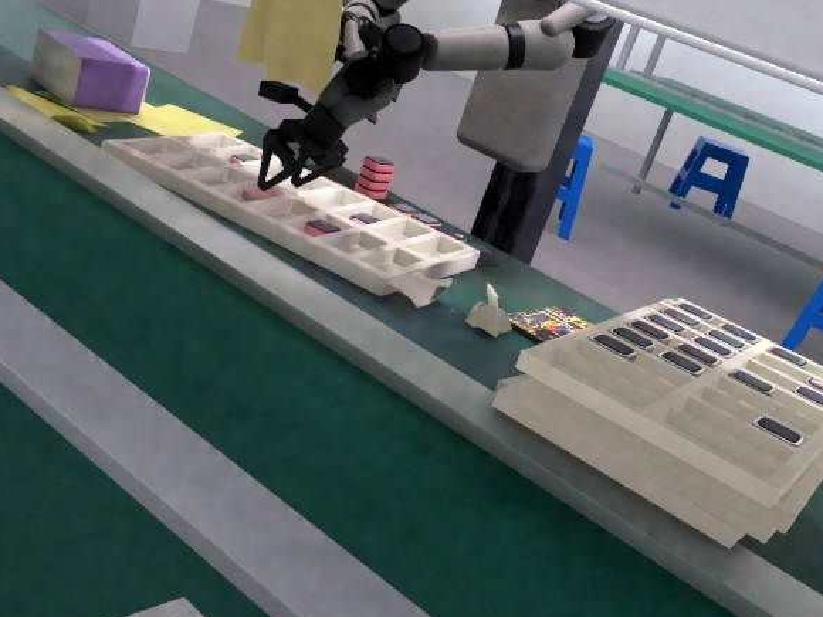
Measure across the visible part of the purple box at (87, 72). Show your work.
True size: about 20.9 cm
Endpoints: (31, 62), (147, 84)
Apparent size = sqrt((147 - 31)^2 + (84 - 62)^2) = 118 px
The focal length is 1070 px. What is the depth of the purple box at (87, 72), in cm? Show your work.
Depth = focal length * true size / apparent size = 1070 * 20.9 / 118 = 189.5 cm
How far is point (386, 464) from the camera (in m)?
0.993
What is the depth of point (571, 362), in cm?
111.5
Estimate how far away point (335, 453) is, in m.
0.982
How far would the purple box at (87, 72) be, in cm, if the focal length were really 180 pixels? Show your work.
Depth = focal length * true size / apparent size = 180 * 20.9 / 118 = 31.9 cm
